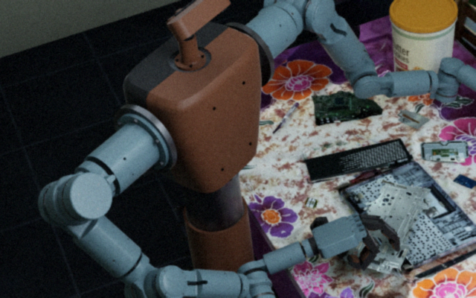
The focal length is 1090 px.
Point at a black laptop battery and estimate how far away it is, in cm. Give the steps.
Location: (323, 167)
Opposite edges: (308, 171), (406, 149)
Span in pixels = sqrt((406 - 308)**2 + (171 - 149)**2) = 100 px
Real span ~ 26.2 cm
Distance from the camera = focal length * real span / span in pixels = 1090 * 26.2 / 100 = 285.6 cm
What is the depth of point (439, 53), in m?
2.92
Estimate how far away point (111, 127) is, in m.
4.26
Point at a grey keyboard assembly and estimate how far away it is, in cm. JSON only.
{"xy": [431, 233], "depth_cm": 257.3}
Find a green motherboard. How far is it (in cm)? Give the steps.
Location: (356, 110)
Opposite edges: (314, 110), (374, 101)
Span in pixels = sqrt((374 - 314)**2 + (110 - 101)**2) = 61 px
Real span ~ 16.7 cm
Distance from the camera = focal length * real span / span in pixels = 1090 * 16.7 / 61 = 298.4 cm
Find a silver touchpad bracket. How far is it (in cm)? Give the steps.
Location: (439, 148)
Opposite edges: (420, 151), (468, 151)
Span in pixels = 468 - 420 = 48 px
Real span ~ 12.1 cm
Distance from the camera = focal length * real span / span in pixels = 1090 * 12.1 / 48 = 274.8 cm
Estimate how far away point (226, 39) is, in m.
2.38
